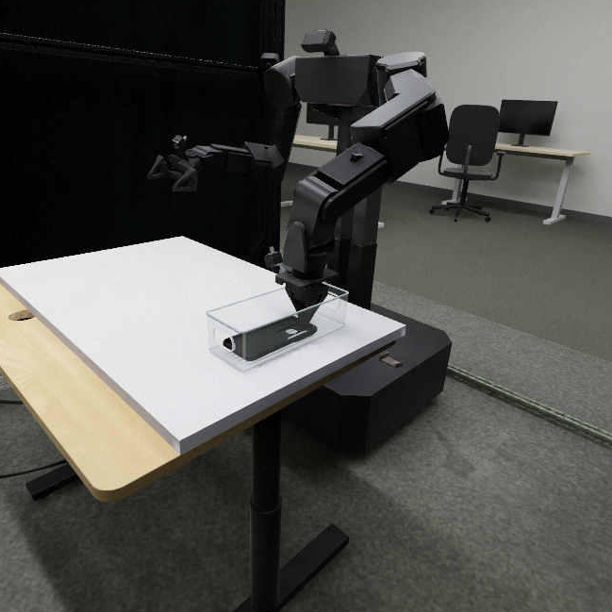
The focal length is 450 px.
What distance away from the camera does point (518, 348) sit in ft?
7.00

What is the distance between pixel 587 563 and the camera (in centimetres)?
111.3

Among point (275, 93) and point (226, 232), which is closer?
point (275, 93)

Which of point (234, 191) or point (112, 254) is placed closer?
point (112, 254)

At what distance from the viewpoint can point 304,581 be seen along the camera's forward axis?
1014mm

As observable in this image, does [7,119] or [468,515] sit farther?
[7,119]

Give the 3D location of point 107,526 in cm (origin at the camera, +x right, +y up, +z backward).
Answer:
(-50.2, -55.8, -116.7)

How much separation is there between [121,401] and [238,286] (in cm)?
43.0

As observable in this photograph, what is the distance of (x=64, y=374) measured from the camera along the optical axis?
2.369ft

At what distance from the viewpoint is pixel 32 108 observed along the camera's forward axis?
1643mm

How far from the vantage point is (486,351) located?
6.876 feet

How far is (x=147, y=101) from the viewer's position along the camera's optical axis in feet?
6.27

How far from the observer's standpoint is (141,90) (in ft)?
6.15

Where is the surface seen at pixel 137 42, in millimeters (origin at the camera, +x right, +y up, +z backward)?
(-662, 1035, -1783)

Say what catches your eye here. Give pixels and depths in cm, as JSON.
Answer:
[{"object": "clear plastic bin", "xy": [273, 318], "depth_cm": 85.0}]

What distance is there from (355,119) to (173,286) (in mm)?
739

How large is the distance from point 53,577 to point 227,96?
1970 mm

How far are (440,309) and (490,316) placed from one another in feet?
0.88
